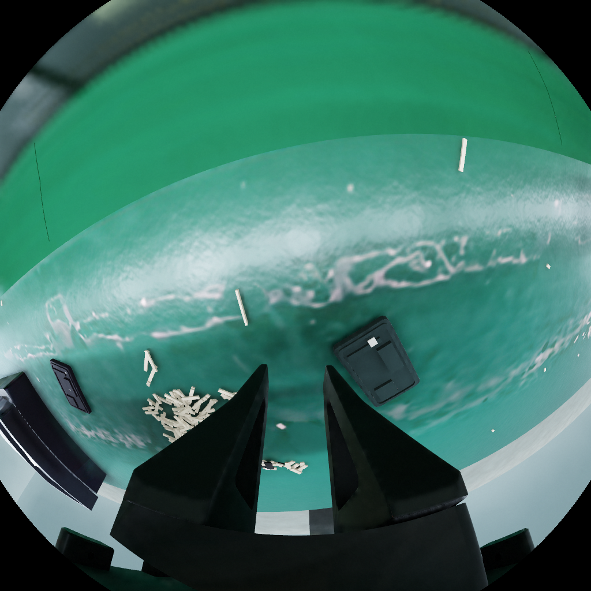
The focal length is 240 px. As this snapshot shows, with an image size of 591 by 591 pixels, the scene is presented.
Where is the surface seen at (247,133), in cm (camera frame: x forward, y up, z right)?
(11.4, 9.3, -2.7)

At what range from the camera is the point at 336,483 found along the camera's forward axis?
0.233 feet

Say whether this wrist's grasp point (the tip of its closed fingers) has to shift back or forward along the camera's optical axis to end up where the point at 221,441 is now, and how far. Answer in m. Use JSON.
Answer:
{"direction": "back", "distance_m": 0.058}

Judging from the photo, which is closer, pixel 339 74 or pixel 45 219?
pixel 339 74

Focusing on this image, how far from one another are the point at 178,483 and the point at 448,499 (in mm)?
52

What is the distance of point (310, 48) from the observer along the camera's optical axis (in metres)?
0.092

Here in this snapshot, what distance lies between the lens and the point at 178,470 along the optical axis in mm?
36

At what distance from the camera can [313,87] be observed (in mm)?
104

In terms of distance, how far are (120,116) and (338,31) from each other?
158 mm

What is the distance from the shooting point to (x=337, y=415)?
74 millimetres

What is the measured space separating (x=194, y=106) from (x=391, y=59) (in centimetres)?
13.0

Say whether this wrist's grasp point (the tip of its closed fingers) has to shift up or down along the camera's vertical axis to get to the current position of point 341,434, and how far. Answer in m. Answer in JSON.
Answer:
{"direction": "down", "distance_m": 0.020}

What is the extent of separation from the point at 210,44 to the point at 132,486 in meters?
0.212

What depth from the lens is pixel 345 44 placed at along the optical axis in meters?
0.090

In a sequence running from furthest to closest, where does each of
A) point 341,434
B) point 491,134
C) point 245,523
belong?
point 491,134 → point 341,434 → point 245,523

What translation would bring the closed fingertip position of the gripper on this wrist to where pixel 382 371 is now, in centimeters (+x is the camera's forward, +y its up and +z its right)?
(4.2, -1.5, 5.8)

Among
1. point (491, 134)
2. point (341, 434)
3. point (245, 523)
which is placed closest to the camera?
point (245, 523)

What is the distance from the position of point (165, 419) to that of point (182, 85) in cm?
25.6

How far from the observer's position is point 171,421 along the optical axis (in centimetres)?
17.1

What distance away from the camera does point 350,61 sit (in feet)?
0.313

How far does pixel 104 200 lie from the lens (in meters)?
0.123

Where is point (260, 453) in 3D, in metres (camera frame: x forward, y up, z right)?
(0.082, -0.064, -0.014)

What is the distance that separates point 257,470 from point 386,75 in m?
0.219

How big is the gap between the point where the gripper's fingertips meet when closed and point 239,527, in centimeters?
7.1

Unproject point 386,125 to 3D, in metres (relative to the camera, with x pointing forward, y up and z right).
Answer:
(0.111, 0.102, 0.054)

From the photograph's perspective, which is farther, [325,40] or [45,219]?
[45,219]
